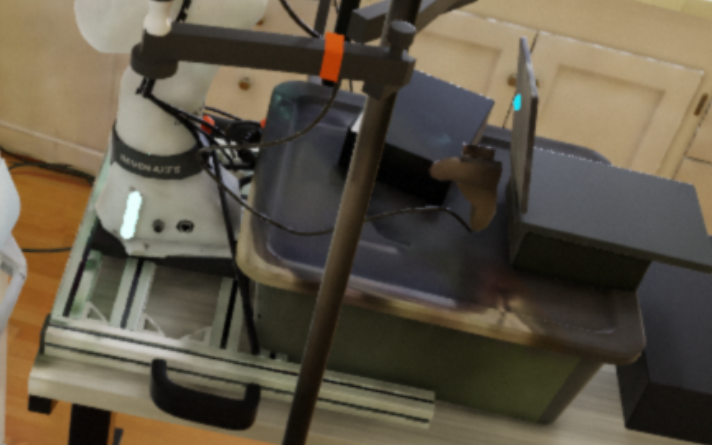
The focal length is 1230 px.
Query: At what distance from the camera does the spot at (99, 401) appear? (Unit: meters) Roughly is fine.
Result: 1.5 m or so.
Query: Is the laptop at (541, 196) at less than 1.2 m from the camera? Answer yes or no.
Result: No
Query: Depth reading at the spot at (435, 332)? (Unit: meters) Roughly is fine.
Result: About 1.5 m.
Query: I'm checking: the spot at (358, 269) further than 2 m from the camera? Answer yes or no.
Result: No
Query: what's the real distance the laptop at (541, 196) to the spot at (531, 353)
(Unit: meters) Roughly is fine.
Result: Best guess: 0.2 m.
